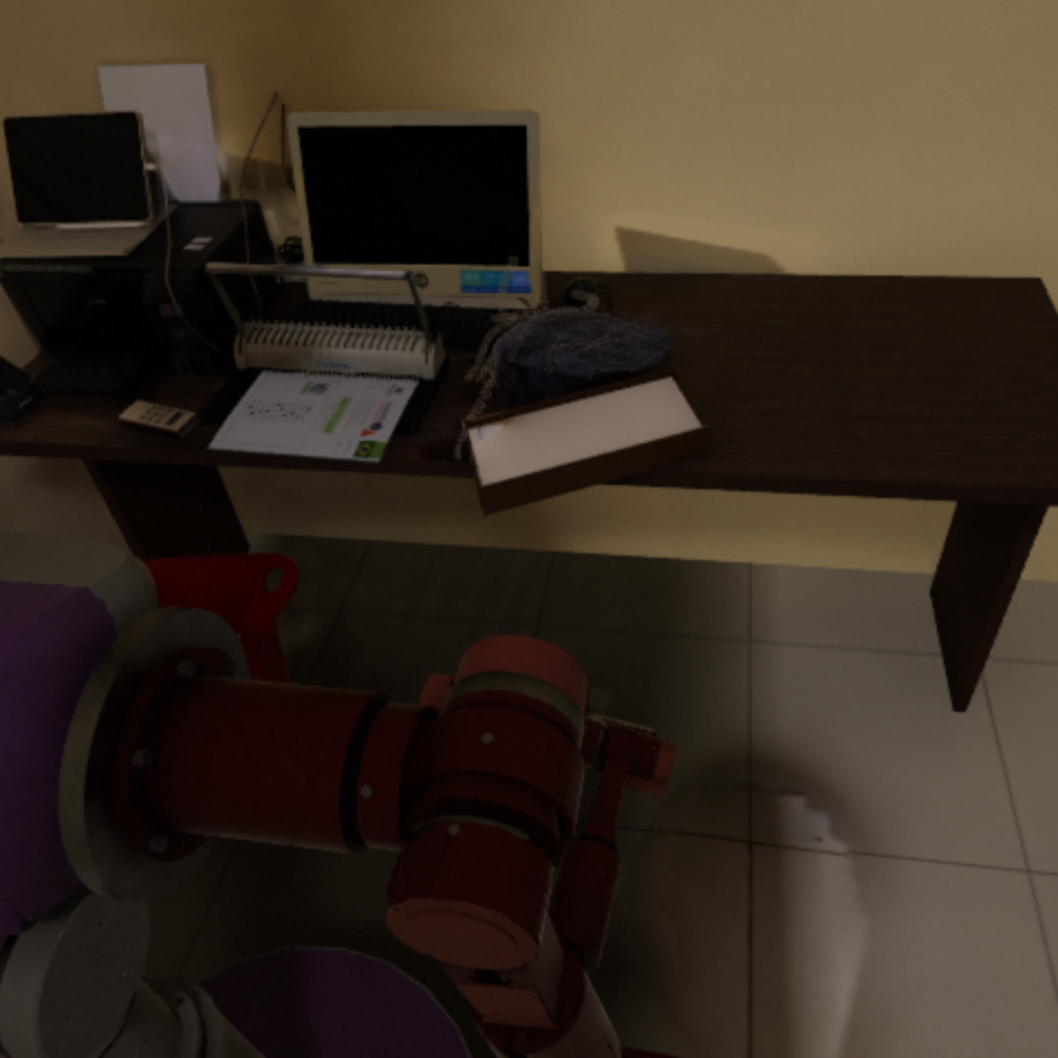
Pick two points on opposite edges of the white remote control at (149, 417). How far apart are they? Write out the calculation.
Real span ≈ 11.8 cm
Endpoints: (123, 413), (193, 426)
Span in pixels = sqrt((193 - 123)^2 + (426 - 413)^2) = 71 px
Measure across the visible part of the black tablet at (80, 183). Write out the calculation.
Real span ≈ 26.4 cm
Endpoints: (79, 112), (82, 257)
Span in pixels = sqrt((82 - 79)^2 + (257 - 112)^2) = 145 px
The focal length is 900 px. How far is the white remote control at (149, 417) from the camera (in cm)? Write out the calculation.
Distance = focal length * real span / span in pixels = 900 * 11.8 / 71 = 149.6 cm
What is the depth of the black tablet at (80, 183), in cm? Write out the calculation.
Distance = focal length * real span / span in pixels = 900 * 26.4 / 145 = 163.9 cm
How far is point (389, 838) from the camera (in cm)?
50.1
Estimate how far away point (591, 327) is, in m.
1.420
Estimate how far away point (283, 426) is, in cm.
139.2
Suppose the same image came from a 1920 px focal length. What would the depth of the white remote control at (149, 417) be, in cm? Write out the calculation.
Distance = focal length * real span / span in pixels = 1920 * 11.8 / 71 = 319.1 cm
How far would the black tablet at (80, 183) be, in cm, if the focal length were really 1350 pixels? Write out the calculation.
Distance = focal length * real span / span in pixels = 1350 * 26.4 / 145 = 245.8 cm
